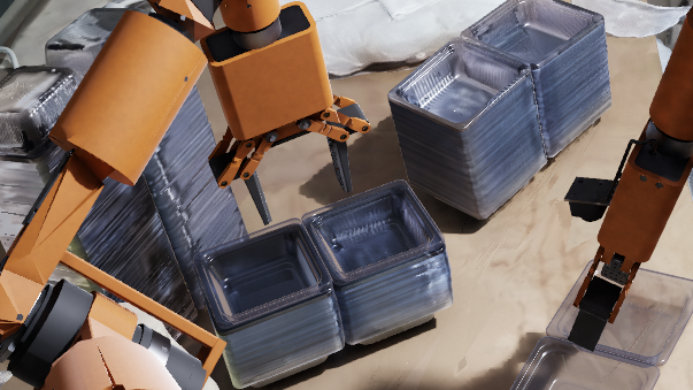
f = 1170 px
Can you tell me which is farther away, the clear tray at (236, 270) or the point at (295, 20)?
the clear tray at (236, 270)
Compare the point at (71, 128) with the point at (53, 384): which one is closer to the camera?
the point at (53, 384)
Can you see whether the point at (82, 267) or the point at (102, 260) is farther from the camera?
the point at (102, 260)
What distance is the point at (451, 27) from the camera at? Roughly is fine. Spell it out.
one hundred thirty-five centimetres
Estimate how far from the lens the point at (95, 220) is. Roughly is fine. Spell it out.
one hundred centimetres
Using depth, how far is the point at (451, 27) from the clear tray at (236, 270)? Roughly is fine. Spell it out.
forty-five centimetres
